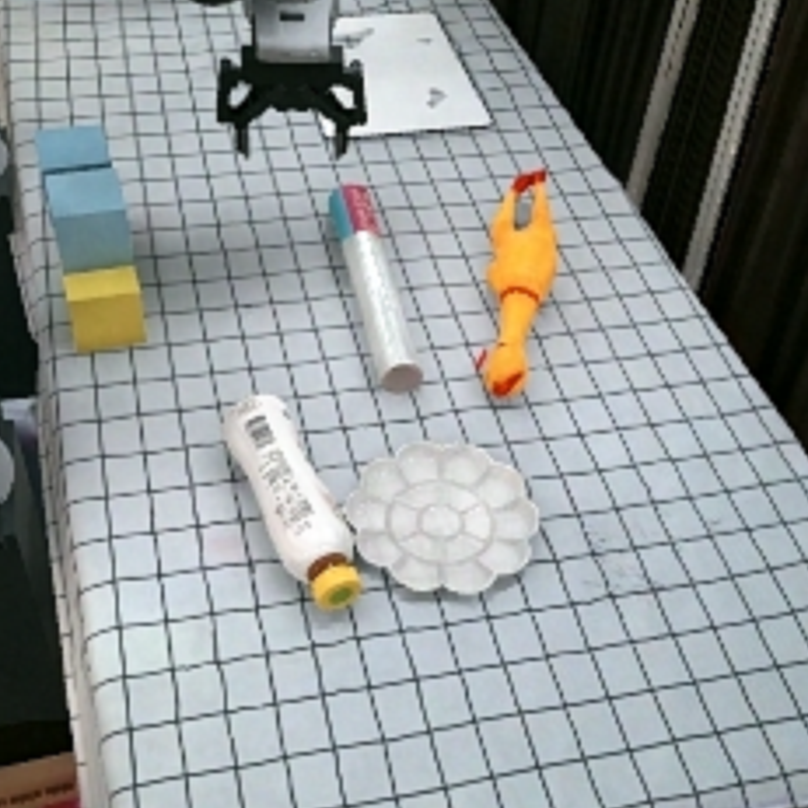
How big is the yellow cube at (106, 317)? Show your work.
Real span: about 8.1 cm
Edges: (99, 269), (112, 349)
Span in the image = sqrt((112 - 99)^2 + (349 - 269)^2) = 81 px
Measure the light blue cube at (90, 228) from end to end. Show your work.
Real span: about 9.6 cm
Edges: (81, 171), (98, 269)
Span in the image = sqrt((98 - 81)^2 + (269 - 171)^2) = 99 px
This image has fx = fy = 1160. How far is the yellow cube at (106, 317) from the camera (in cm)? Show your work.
Depth = focal length * real span / span in the image = 1160 * 8.1 / 81 = 116.0 cm
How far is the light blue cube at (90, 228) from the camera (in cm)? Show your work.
Depth = focal length * real span / span in the image = 1160 * 9.6 / 99 = 112.5 cm
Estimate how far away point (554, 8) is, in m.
1.90
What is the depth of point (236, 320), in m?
1.23
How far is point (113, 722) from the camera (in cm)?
91.6
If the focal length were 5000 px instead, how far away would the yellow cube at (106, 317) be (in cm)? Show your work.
Depth = focal length * real span / span in the image = 5000 * 8.1 / 81 = 500.0 cm
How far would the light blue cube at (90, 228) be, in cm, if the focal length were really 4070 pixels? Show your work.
Depth = focal length * real span / span in the image = 4070 * 9.6 / 99 = 394.7 cm
